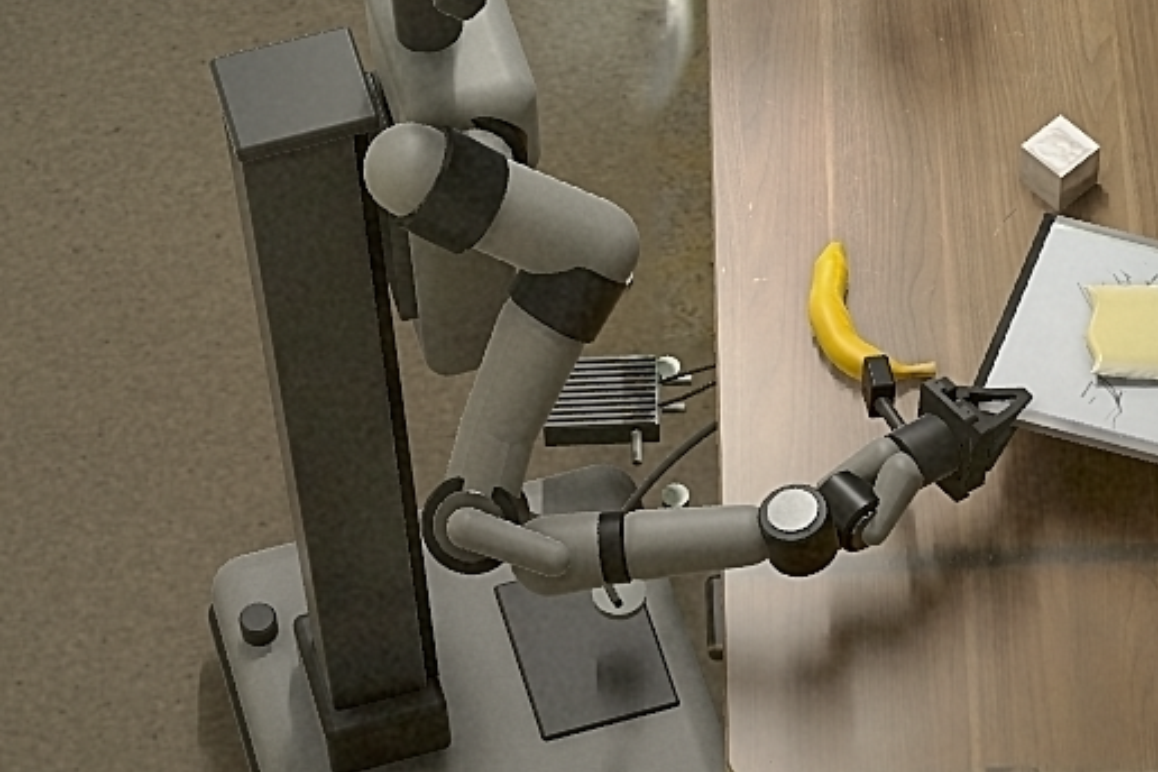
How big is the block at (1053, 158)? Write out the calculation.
True size ≈ 7.5 cm
Edge pixels: (1032, 136), (1085, 190)
Size in the image = √((1085 - 1032)² + (190 - 136)²) = 76 px
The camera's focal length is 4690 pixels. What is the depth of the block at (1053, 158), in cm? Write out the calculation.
Distance = focal length × true size / size in the image = 4690 × 7.5 / 76 = 462.8 cm
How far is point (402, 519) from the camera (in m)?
4.560
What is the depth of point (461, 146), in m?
3.960
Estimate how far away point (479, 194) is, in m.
3.959
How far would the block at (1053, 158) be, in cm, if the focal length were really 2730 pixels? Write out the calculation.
Distance = focal length × true size / size in the image = 2730 × 7.5 / 76 = 269.4 cm
